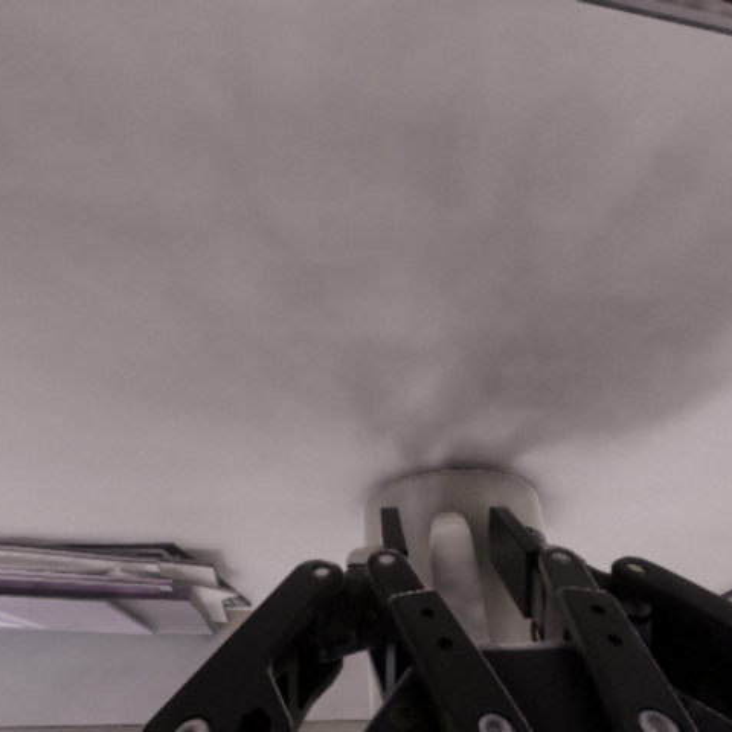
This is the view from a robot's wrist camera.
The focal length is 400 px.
[request] gap between jaw tips and the purple magazine located at (122, 587)?
1) 19.6 inches 2) 10.0 inches
[reply] 2) 10.0 inches
[request] The surface at (662, 479) is how far from the camera?
1) 0.9 inches 2) 2.0 inches 3) 8.5 inches 4) 4.1 inches
[reply] 3) 8.5 inches
[request] Going 3 inches along the direction the fingers point: short of the surface at (170, 470) still?
1) Yes 2) No
[reply] 2) No
[request] If the end effector should aim straight at the surface at (170, 470), what in-plane move is needed?
1) 5.1 inches to the right and 0.4 inches up 2) 5.1 inches to the left and 0.4 inches up
[reply] 2) 5.1 inches to the left and 0.4 inches up
[request] To aim at the surface at (662, 479), where should the TCP go, across and up or down?
1) 5.1 inches to the right and 0.0 inches up 2) 5.1 inches to the left and 0.0 inches up
[reply] 1) 5.1 inches to the right and 0.0 inches up
